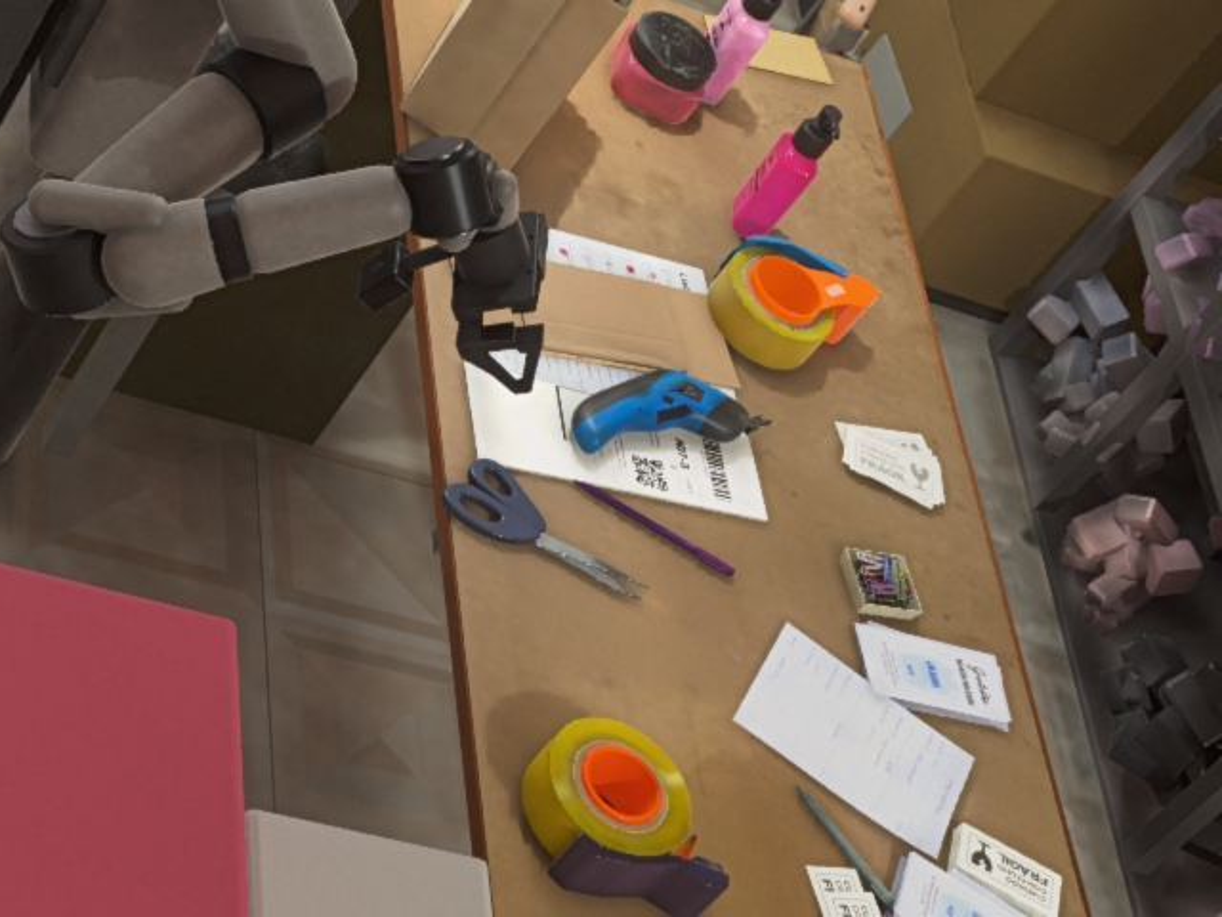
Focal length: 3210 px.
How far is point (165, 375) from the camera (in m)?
3.911
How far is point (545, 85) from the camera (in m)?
2.944
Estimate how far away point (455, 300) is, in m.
2.473
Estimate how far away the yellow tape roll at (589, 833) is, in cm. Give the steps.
True size ≈ 15.5 cm
Edge pixels: (567, 724), (652, 903)
Size in the image = √((652 - 567)² + (903 - 724)²) = 198 px
Distance from the camera = focal length × true size / size in the image = 3210 × 15.5 / 198 = 251.3 cm
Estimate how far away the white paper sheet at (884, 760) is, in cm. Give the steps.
True size ≈ 20.5 cm
Edge pixels: (760, 671), (953, 810)
Size in the image = √((953 - 760)² + (810 - 671)²) = 238 px
Distance from the camera = focal length × true size / size in the image = 3210 × 20.5 / 238 = 276.5 cm
